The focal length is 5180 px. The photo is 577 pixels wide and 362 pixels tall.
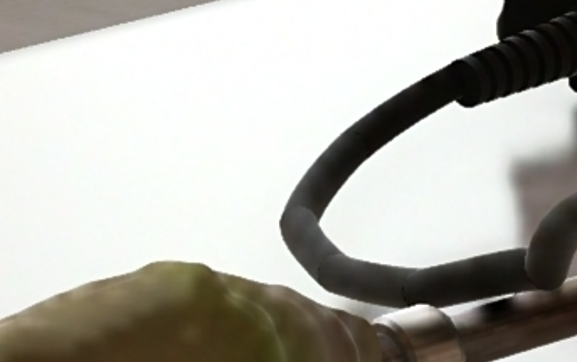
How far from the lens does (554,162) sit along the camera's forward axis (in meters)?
0.797

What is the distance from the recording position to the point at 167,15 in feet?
2.955

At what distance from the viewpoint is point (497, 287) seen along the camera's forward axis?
63.5cm

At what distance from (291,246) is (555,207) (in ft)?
0.359

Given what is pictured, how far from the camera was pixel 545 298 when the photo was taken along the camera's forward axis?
25.15 inches

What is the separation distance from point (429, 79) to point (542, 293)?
5.59 inches

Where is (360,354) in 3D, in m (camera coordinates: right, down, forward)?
(0.009, 0.021, 0.619)

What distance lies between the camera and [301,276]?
745 millimetres

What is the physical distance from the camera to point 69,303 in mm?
598

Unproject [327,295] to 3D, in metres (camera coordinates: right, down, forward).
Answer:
(0.005, 0.016, 0.735)

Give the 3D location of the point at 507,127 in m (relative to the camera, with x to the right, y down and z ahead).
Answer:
(0.035, -0.009, 0.818)

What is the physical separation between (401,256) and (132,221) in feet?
0.155

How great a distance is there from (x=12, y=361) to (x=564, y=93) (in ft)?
0.868

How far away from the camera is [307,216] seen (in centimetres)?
72.1

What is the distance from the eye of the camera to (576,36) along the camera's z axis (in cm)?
79.0

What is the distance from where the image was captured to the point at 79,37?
2.915 feet
